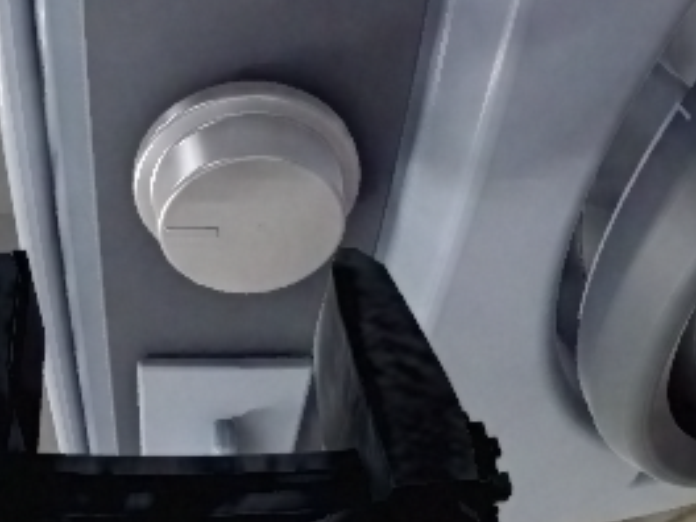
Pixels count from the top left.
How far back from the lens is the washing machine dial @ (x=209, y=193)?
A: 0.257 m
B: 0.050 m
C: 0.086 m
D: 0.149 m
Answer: D
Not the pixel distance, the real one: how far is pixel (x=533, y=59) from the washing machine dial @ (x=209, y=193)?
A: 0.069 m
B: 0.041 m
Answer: A
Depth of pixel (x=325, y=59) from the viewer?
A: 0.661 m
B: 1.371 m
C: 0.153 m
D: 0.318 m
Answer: C
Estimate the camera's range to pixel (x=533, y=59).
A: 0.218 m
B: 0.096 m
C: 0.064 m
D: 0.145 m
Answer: D
